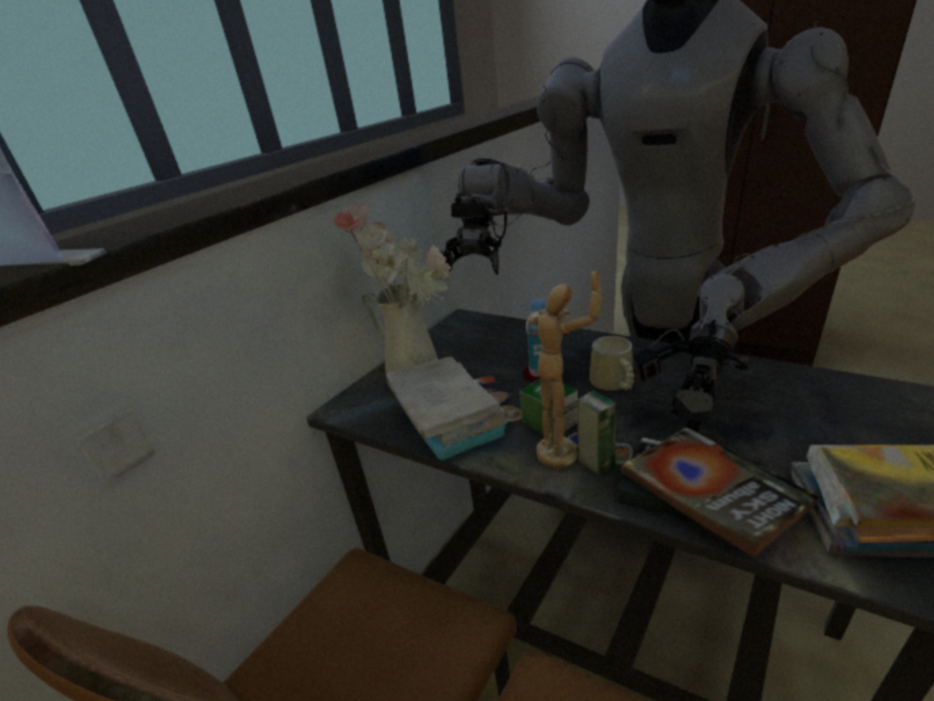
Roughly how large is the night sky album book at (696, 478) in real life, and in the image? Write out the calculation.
Actual span ≈ 23.5 cm
Opposite edges: (645, 451), (787, 527)
Span in pixels = √((787 - 645)² + (527 - 451)²) = 161 px
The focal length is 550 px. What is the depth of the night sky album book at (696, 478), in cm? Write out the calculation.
Distance = focal length × actual span / span in pixels = 550 × 23.5 / 161 = 80.3 cm
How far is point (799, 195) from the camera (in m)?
2.183
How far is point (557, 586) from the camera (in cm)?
167.2
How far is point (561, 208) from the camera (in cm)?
144.5
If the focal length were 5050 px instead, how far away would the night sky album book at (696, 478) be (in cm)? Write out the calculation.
Distance = focal length × actual span / span in pixels = 5050 × 23.5 / 161 = 737.1 cm
